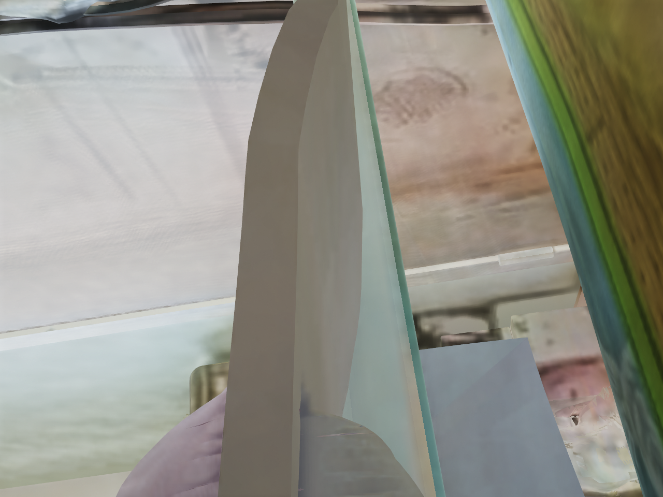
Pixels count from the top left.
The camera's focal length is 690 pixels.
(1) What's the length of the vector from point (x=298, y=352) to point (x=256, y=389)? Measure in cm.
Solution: 0.7
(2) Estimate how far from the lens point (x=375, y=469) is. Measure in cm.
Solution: 7.1
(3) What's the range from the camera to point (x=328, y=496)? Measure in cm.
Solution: 6.9
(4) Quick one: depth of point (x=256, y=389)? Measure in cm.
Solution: 6.4
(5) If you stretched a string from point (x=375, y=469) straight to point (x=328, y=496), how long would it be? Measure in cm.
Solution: 0.6
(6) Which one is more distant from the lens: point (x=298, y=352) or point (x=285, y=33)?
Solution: point (x=285, y=33)
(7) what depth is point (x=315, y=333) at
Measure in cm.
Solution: 8.8
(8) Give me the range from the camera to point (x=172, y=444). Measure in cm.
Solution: 6.9
